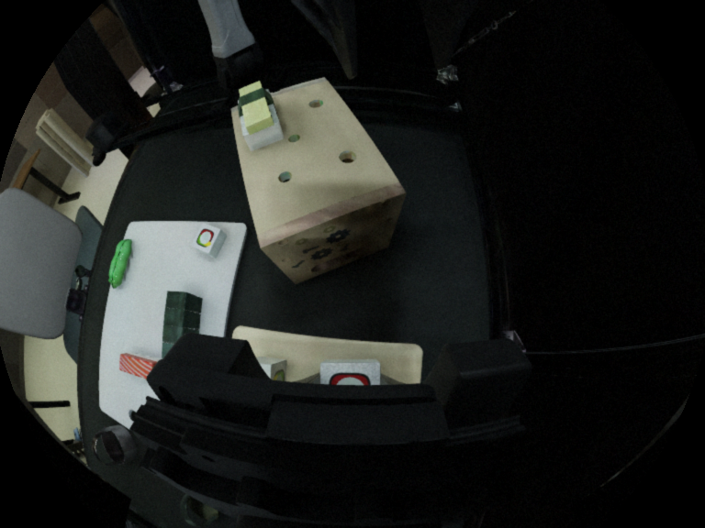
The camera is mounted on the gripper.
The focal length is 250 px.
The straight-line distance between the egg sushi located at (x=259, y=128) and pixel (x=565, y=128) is 11.8 in.
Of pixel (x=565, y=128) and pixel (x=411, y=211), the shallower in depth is pixel (x=565, y=128).
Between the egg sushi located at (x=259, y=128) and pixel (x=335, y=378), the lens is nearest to pixel (x=335, y=378).
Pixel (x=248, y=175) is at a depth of 8.1 in.
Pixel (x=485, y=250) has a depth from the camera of 12.6 in.
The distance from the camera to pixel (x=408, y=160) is 14.3 in.
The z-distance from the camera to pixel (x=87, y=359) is 10.2 in.
